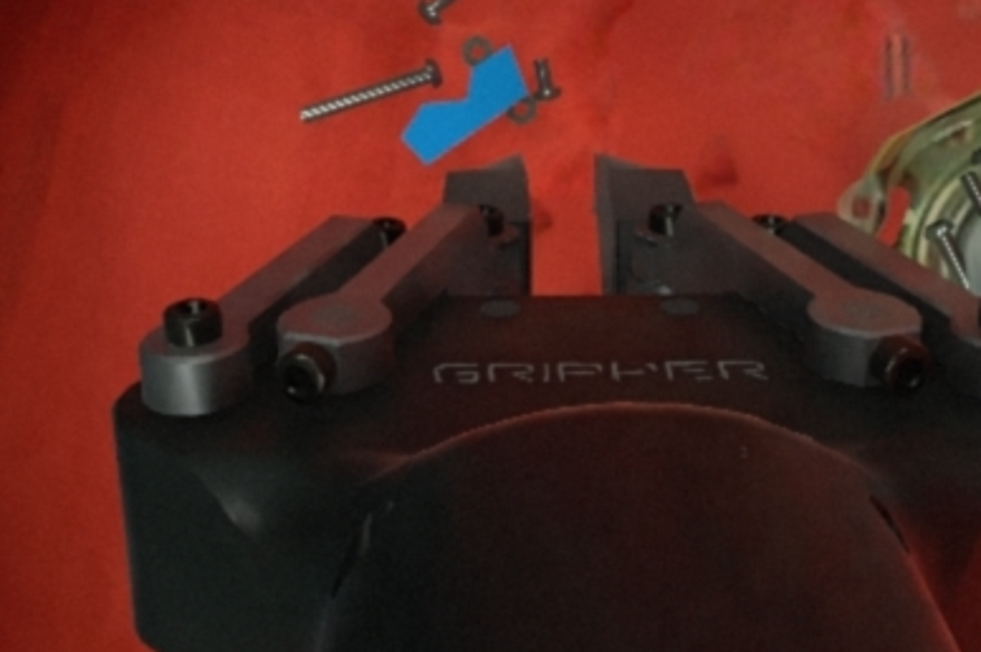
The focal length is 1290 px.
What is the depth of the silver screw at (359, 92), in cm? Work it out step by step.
True size ≈ 2.9 cm
Endpoints: (301, 109), (441, 70)
Apparent size = √((441 − 301)² + (109 − 70)²) = 145 px
Distance = focal length × true size ÷ apparent size = 1290 × 2.9 ÷ 145 = 25.8 cm
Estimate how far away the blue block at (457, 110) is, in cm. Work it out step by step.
True size ≈ 2.6 cm
Endpoints: (407, 146), (517, 69)
Apparent size = √((517 − 407)² + (146 − 69)²) = 134 px
Distance = focal length × true size ÷ apparent size = 1290 × 2.6 ÷ 134 = 25.0 cm
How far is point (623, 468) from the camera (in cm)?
8.6
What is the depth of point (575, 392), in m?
0.124
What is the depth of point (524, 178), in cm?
19.6
